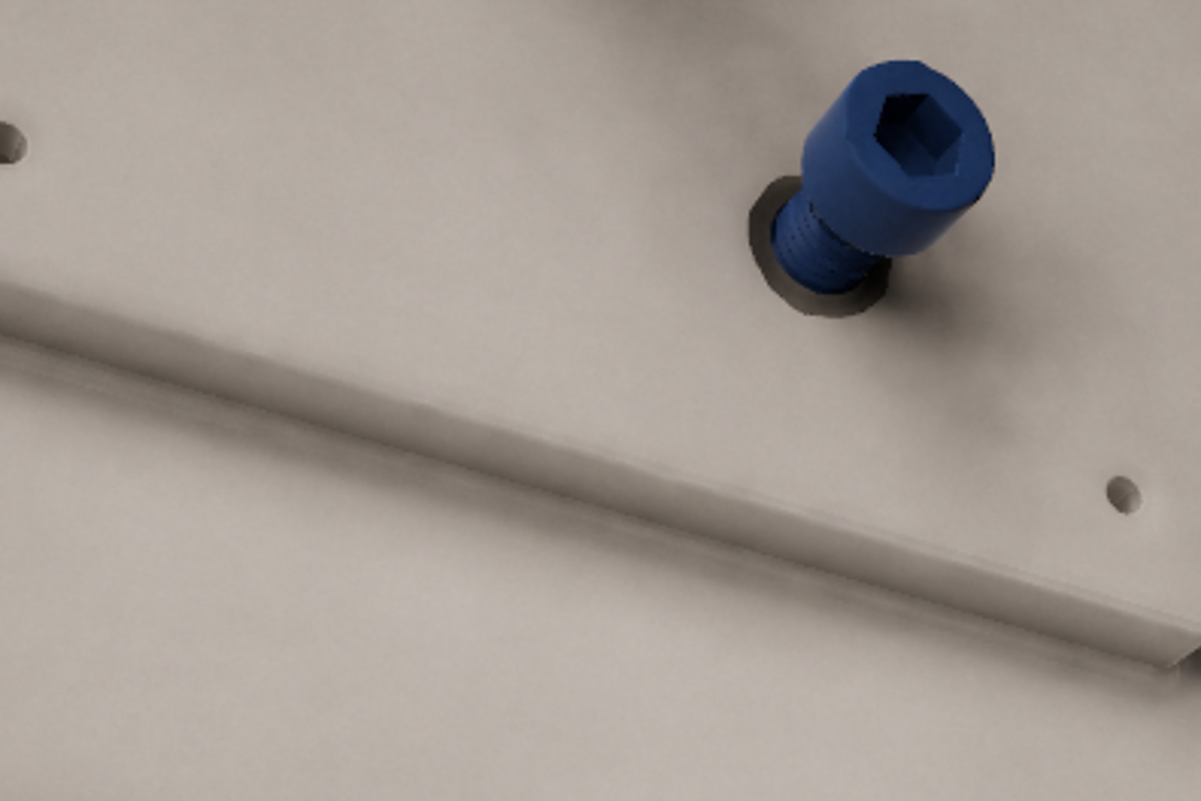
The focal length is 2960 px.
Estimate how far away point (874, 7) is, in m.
0.249
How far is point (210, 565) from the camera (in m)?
0.212
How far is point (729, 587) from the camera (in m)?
0.232
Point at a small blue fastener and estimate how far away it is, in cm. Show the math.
Location: (893, 198)
Endpoints: (815, 121), (937, 242)
Apparent span = √((937 - 815)² + (242 - 121)²) = 172 px
Actual span ≈ 1.3 cm
Depth = focal length · actual span / apparent span = 2960 · 1.3 / 172 = 22.4 cm
